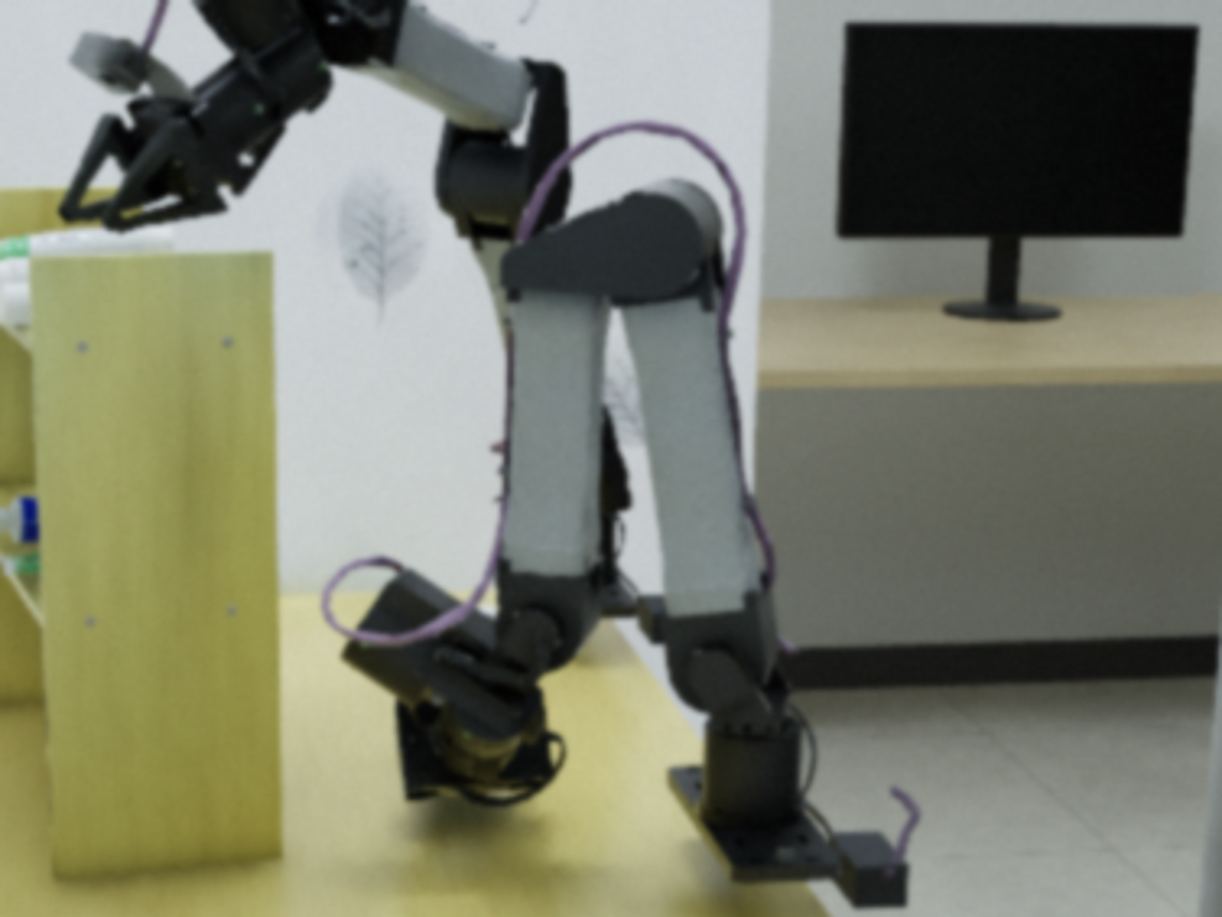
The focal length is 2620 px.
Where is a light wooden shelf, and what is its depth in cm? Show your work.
Location: (157, 359)
Endpoints: (106, 253), (133, 874)
Size in the image = sqrt((133 - 106)^2 + (874 - 253)^2) = 622 px
Real size: about 39.8 cm
Distance from the camera = focal length * real size / size in the image = 2620 * 39.8 / 622 = 167.6 cm
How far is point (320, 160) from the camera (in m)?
2.318
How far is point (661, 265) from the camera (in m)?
1.551
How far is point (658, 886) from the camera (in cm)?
168.6
